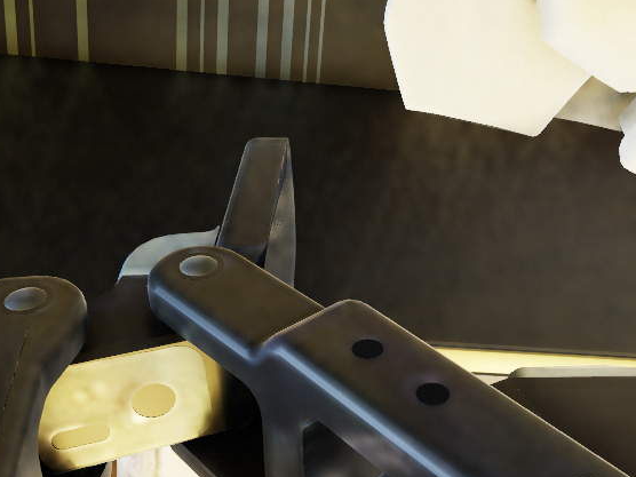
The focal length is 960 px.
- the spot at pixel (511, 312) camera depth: 23.2 centimetres
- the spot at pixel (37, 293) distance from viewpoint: 11.2 centimetres
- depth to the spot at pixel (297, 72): 35.5 centimetres
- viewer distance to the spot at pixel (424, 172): 29.7 centimetres
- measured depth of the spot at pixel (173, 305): 11.1 centimetres
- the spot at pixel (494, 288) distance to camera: 24.1 centimetres
